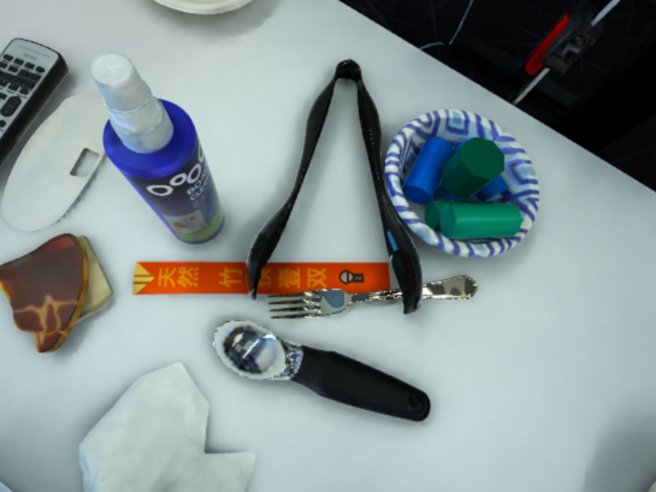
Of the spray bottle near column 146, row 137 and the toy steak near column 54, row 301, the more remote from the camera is the toy steak.
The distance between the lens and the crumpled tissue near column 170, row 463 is 25.2 cm.
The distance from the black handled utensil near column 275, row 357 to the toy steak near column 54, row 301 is 17.7 cm.
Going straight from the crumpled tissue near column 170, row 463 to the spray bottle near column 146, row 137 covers 21.4 cm.
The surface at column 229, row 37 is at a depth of 40.1 cm.
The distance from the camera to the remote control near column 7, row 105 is 32.0 cm.
